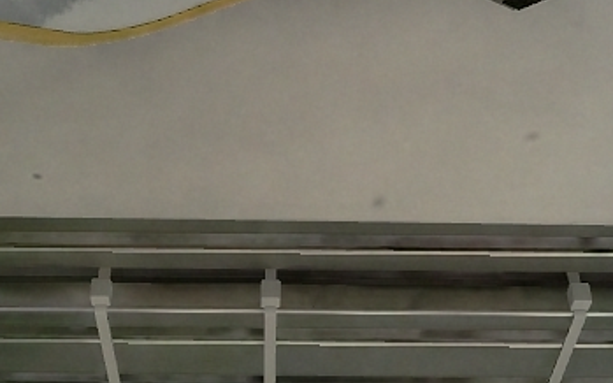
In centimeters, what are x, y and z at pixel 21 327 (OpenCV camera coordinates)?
(-9.4, 4.5, 37.6)

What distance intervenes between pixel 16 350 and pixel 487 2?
20.4cm

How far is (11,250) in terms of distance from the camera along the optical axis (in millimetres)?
355

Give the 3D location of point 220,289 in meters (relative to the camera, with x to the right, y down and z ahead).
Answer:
(-0.027, 0.031, 0.363)

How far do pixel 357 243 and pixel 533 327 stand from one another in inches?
2.45

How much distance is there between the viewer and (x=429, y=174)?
301mm

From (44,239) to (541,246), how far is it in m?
0.157

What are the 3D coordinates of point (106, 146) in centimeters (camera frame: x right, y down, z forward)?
(-5.1, -1.1, 29.0)

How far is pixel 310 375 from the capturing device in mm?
389

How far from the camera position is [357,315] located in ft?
1.183

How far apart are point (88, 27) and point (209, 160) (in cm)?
8.6

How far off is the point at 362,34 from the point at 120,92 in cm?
6.0

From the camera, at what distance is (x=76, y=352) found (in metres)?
0.377

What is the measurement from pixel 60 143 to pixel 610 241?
7.01 inches

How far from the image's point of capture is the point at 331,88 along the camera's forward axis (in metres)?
0.275

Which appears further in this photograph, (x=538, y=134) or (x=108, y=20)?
(x=538, y=134)

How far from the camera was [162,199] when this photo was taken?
1.007 ft

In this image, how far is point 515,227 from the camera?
1.143 feet

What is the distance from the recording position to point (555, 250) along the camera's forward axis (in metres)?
0.361
